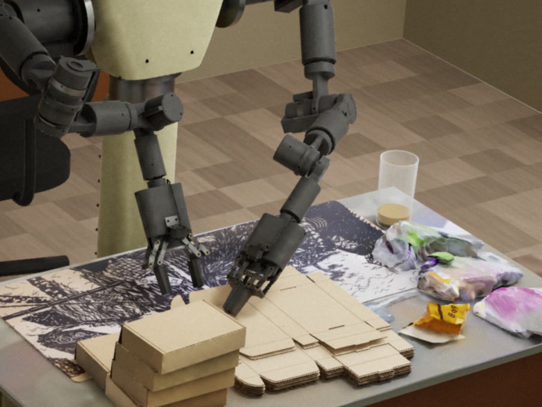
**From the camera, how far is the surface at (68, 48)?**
4.62 metres.

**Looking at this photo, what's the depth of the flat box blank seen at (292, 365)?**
4.31 metres.

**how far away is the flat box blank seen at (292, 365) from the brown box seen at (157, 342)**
0.35 metres.

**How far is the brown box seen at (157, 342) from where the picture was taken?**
4.06 metres.

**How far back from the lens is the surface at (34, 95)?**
5.50 metres.

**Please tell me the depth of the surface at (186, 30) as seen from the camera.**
4.70 metres.

